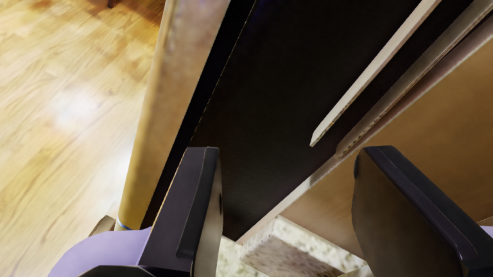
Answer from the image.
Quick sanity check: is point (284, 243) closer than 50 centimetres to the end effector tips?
yep

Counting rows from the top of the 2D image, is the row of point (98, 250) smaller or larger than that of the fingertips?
larger

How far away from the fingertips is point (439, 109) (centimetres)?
16.7

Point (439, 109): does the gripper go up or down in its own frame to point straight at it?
down

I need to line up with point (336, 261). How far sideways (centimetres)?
right: 8.1

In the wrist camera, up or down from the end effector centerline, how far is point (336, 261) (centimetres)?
down: 20.6

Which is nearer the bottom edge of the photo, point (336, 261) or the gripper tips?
point (336, 261)

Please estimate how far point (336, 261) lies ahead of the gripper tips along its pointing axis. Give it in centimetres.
20.1

